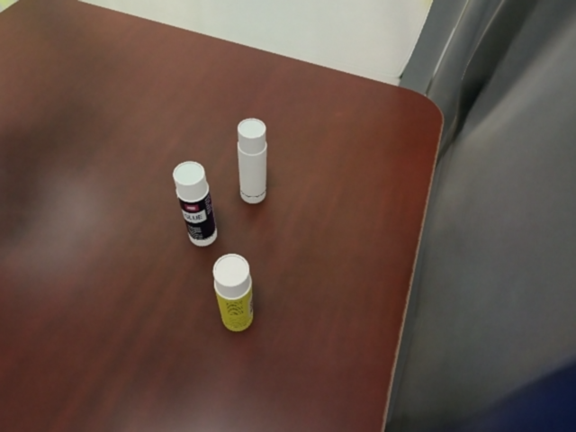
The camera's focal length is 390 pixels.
Q1. Which of these two is further from the camera: the yellow glue stick at (x=235, y=309), the spot at (x=51, y=30)?
A1. The spot at (x=51, y=30)

Q2. Which of these two is further from the camera: the white glue stick at (x=253, y=190), the spot at (x=331, y=412)?
A2. The white glue stick at (x=253, y=190)

Q3. Which of these two is further from the camera: the spot at (x=38, y=7), the spot at (x=211, y=178)?
A3. The spot at (x=38, y=7)

Q4. Which of these two is further from the camera: the spot at (x=136, y=370), the spot at (x=66, y=34)?
A4. The spot at (x=66, y=34)

